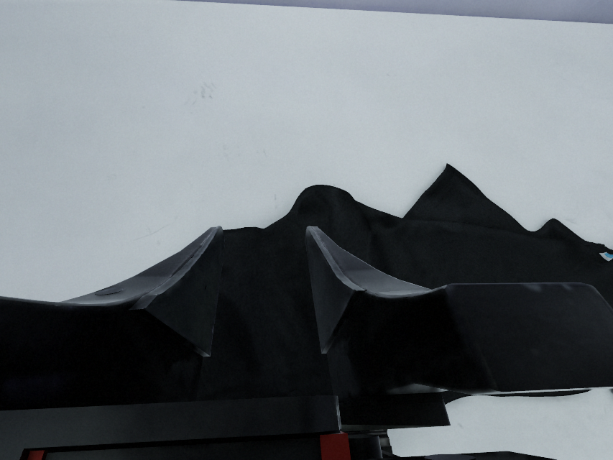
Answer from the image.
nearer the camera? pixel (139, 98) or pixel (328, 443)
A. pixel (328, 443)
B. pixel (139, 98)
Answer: A.
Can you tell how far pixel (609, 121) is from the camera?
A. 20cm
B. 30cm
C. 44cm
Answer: C.
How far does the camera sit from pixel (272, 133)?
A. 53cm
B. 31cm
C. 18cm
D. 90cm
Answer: B.
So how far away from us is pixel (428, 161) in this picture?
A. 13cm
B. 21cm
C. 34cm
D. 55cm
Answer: C.
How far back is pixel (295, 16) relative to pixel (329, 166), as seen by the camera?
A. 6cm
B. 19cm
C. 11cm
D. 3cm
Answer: C.
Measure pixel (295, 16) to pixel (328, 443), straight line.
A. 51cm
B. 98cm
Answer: A.
